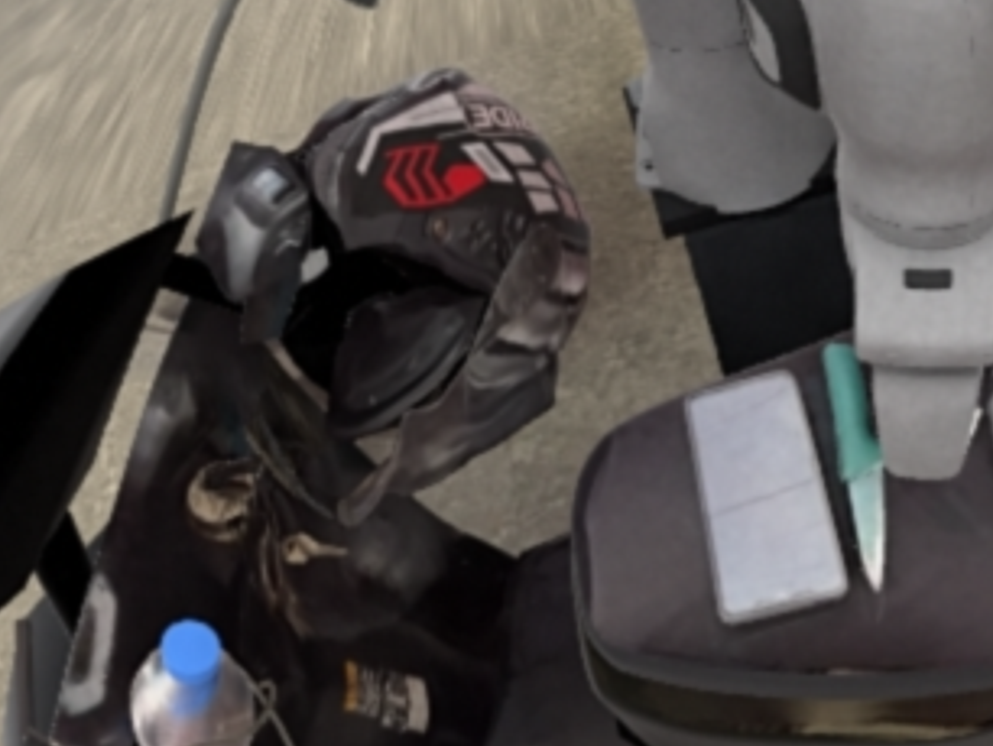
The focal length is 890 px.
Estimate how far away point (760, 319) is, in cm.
77.5
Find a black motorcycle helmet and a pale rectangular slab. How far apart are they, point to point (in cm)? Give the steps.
Black motorcycle helmet: pixel (394, 180), depth: about 52.6 cm
Pale rectangular slab: pixel (751, 543), depth: about 51.5 cm
Offset in the image plane: about 30.7 cm
Depth offset = 52.6 - 51.5 = 1.1 cm
Distance = sqrt(offset in the image plane^2 + depth offset^2) = sqrt(30.7^2 + 1.1^2) = 30.7 cm
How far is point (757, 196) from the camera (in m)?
0.670
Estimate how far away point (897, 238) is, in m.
0.376
